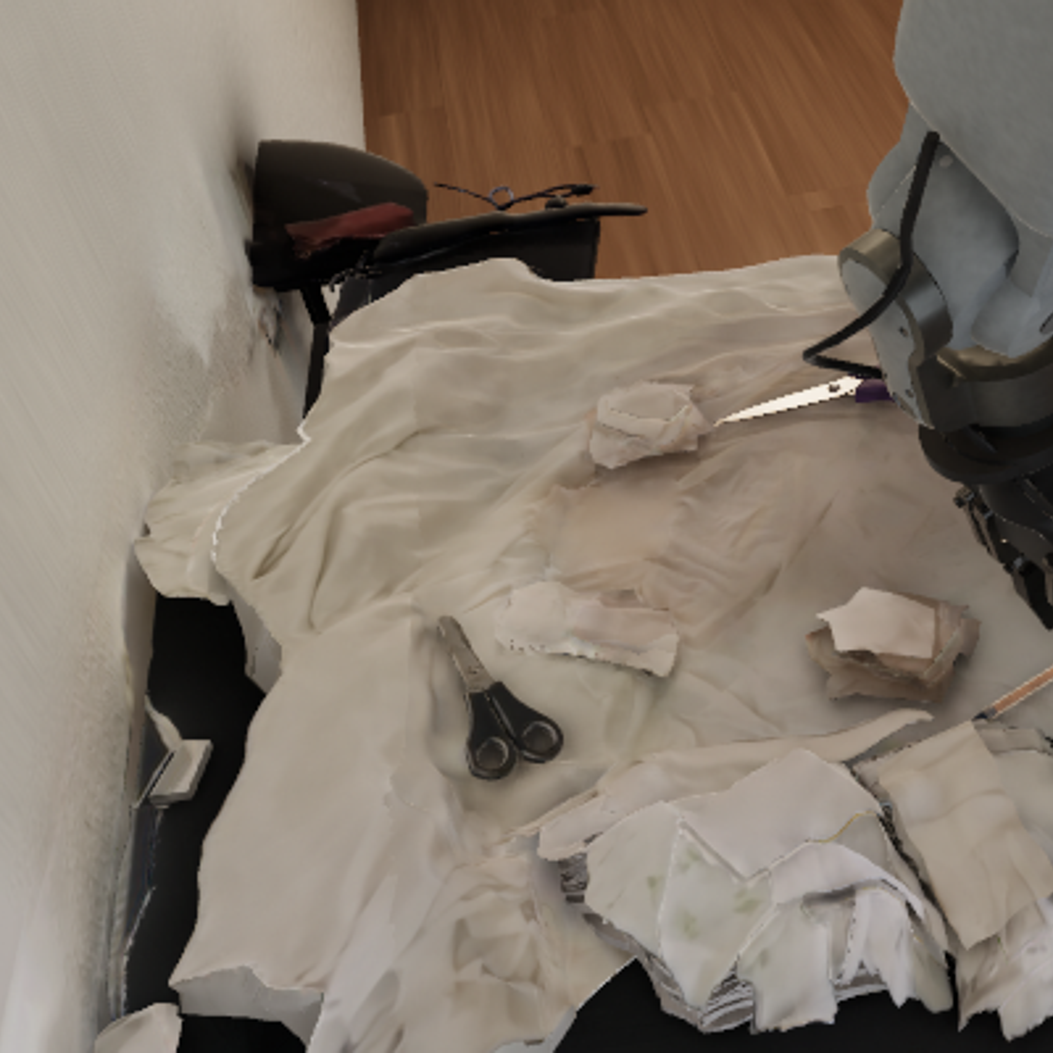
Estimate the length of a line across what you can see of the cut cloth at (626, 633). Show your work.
Physical span ≈ 6.2 cm
Endpoints: (577, 621), (676, 646)
Apparent span = √((676 − 577)² + (646 − 621)²) = 102 px
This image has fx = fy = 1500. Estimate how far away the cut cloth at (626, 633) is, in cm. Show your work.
Distance from the camera = focal length × physical span ÷ apparent span = 1500 × 6.2 ÷ 102 = 91.2 cm
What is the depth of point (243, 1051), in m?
0.750
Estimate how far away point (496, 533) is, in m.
0.972
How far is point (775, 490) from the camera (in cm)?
100.4
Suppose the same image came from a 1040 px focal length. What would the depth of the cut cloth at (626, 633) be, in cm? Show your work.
Distance from the camera = focal length × physical span ÷ apparent span = 1040 × 6.2 ÷ 102 = 63.2 cm
